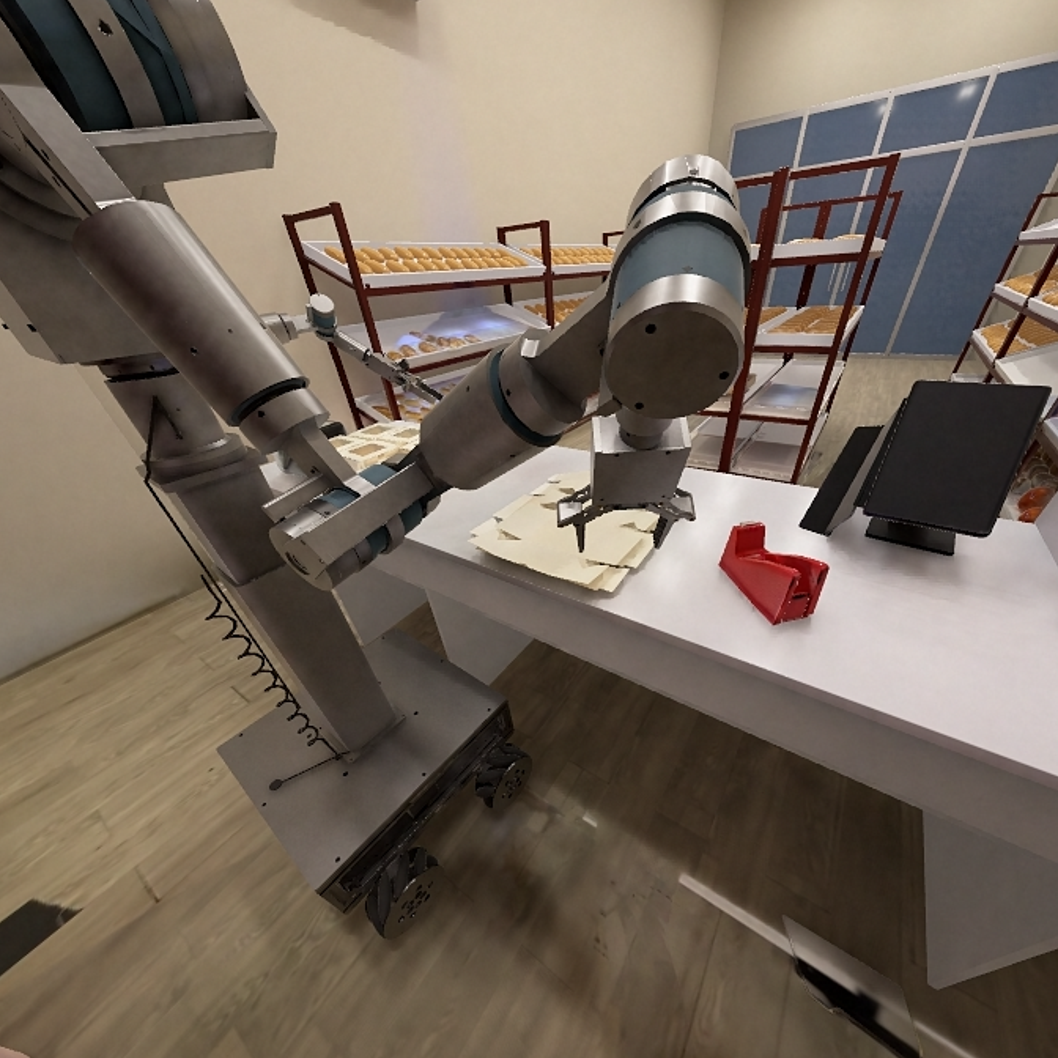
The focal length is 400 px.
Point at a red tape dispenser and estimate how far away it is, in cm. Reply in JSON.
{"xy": [794, 577], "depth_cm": 56.4}
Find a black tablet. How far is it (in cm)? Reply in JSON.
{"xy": [890, 473], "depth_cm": 67.0}
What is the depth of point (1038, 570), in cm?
68.2
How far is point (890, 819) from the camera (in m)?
1.167
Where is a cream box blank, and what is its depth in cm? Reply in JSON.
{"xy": [536, 537], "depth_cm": 81.9}
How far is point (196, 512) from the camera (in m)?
0.643
